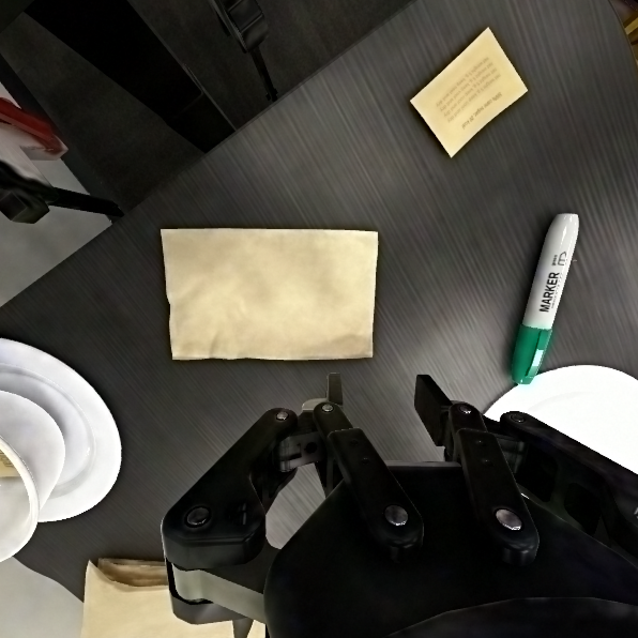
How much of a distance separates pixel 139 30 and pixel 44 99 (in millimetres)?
1043

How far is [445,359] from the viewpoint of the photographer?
9.56 inches

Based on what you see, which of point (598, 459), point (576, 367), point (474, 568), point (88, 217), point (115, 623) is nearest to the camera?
point (474, 568)

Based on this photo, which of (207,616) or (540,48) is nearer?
(207,616)

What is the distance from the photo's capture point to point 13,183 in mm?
213

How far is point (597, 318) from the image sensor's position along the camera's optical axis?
0.760ft

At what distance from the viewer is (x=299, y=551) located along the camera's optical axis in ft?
0.20

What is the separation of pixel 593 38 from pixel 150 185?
3.865ft

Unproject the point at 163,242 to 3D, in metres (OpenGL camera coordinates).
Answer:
(-0.117, 0.058, -0.220)

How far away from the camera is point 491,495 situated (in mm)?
68

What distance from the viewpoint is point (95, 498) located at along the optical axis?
269 millimetres

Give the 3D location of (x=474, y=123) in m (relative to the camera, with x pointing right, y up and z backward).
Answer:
(0.108, 0.134, -0.193)

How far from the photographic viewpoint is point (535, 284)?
216mm

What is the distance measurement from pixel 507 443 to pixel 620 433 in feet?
0.81

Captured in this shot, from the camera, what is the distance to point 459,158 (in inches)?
8.06

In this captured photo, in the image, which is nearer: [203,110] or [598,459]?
[598,459]

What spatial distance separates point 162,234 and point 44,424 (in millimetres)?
179
